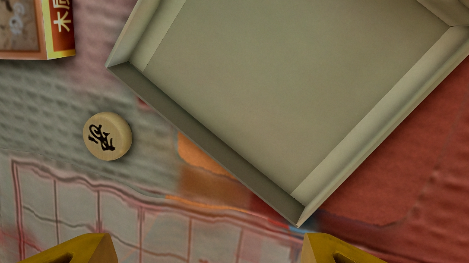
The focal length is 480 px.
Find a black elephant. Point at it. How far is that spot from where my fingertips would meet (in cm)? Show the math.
Where the fingertips would meet: pixel (208, 247), depth ≈ 10.6 cm
Black elephant: pixel (103, 127), depth ≈ 25.4 cm
Ahead = object depth - fingertip depth = 25.4 - 10.6 = 14.8 cm
Right of the fingertips ≈ -6.6 cm
Down from the fingertips ≈ -3.5 cm
Straight-line distance = √(ahead² + right² + down²) = √(14.8² + (-6.6)² + (-3.5)²) = 16.6 cm
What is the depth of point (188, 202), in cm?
26.4
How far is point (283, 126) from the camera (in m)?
0.228
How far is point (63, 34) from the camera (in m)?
0.247
